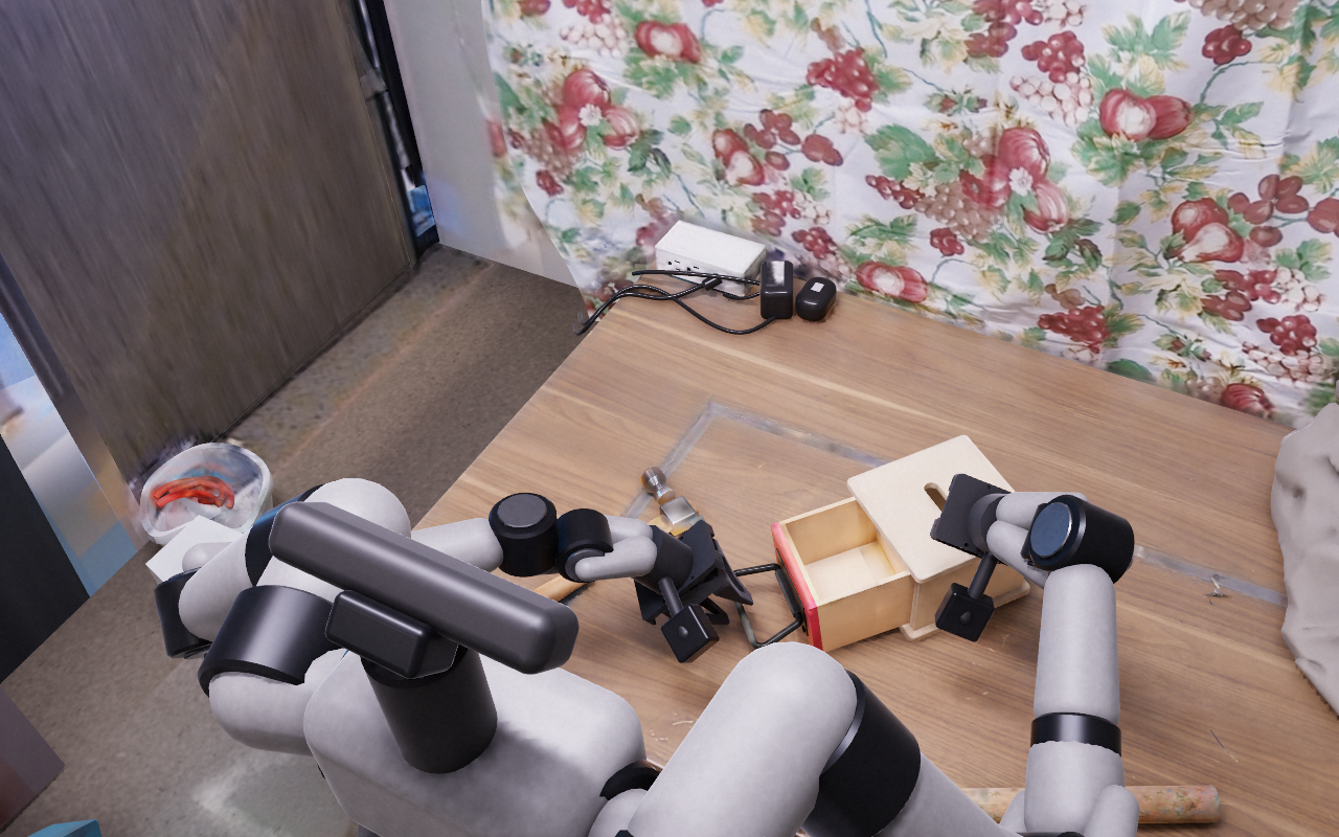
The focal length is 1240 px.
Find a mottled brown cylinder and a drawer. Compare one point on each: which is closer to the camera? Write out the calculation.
Mottled brown cylinder: at (1152, 799), depth ≈ 113.4 cm
Drawer: at (849, 582), depth ≈ 134.9 cm
Depths: 113.4 < 134.9
Closer: mottled brown cylinder
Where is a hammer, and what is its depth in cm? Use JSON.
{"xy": [683, 512], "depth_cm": 141.7}
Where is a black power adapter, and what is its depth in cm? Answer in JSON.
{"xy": [777, 279], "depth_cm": 165.4}
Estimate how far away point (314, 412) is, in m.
2.862
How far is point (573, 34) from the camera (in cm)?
160.8
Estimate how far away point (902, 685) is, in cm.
127.0
